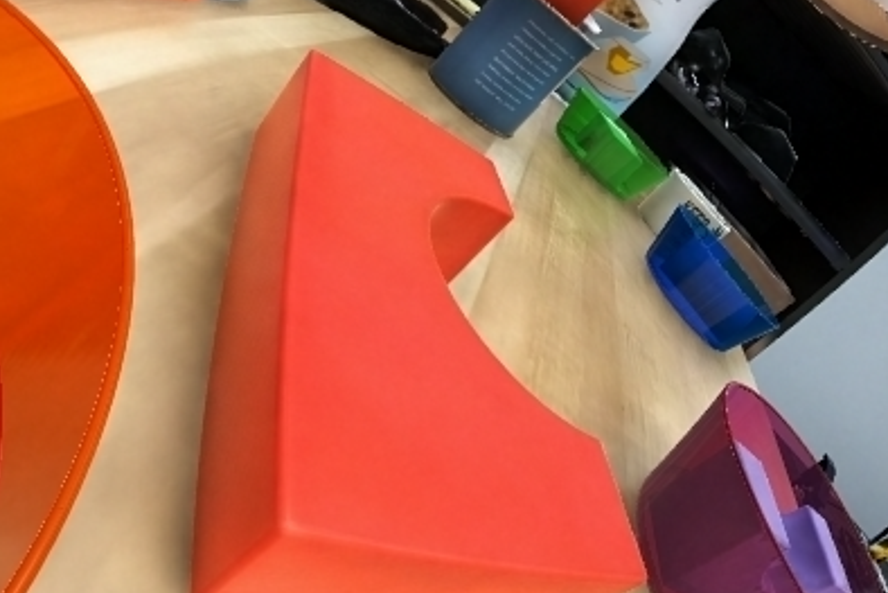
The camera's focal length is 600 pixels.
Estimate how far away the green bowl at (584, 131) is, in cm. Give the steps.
Real size ≈ 10.2 cm
Edges: (566, 108), (647, 189)
Apparent size = √((647 − 566)² + (189 − 108)²) = 115 px
Distance from the camera = focal length × real size / apparent size = 600 × 10.2 / 115 = 53.2 cm
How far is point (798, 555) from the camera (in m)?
0.186
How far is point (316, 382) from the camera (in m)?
0.082
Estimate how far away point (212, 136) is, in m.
0.164
